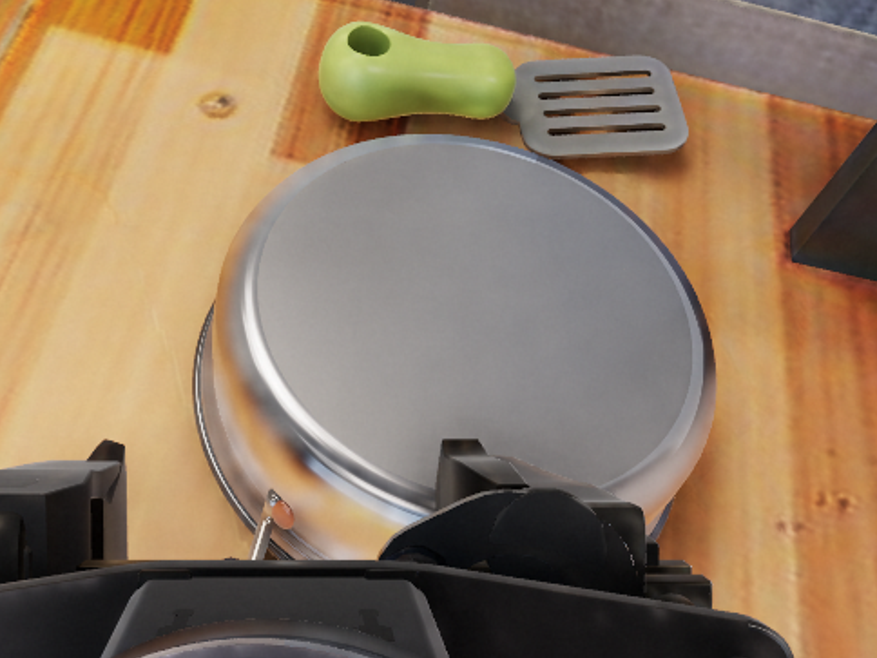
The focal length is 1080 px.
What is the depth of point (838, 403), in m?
0.232
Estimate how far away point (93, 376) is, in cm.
21.3
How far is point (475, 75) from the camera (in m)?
0.256
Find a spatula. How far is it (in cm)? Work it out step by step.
Position in the image: (361, 87)
Opposite edges: (319, 73), (684, 118)
Size in pixels = sqrt((684 - 319)^2 + (118 - 73)^2) = 368 px
Real size ≈ 9.2 cm
Distance = focal length * real size / size in pixels = 1080 * 9.2 / 368 = 27.0 cm
